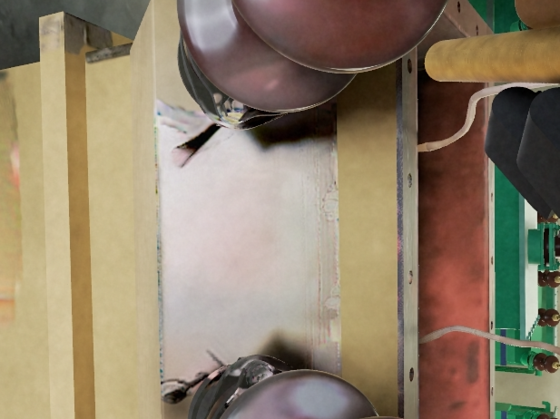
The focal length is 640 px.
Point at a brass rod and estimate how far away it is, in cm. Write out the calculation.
Position in the image: (458, 54)
Opposite edges: (492, 34), (492, 82)
Size in the image = 82 - 34 = 48 px
Real size: about 1.3 cm
Distance = focal length * real size / size in the image = 640 * 1.3 / 48 = 17.3 cm
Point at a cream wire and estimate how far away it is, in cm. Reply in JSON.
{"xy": [470, 330], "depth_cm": 56.4}
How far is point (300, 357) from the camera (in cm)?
58.7
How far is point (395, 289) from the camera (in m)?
0.566
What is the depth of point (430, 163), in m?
0.830
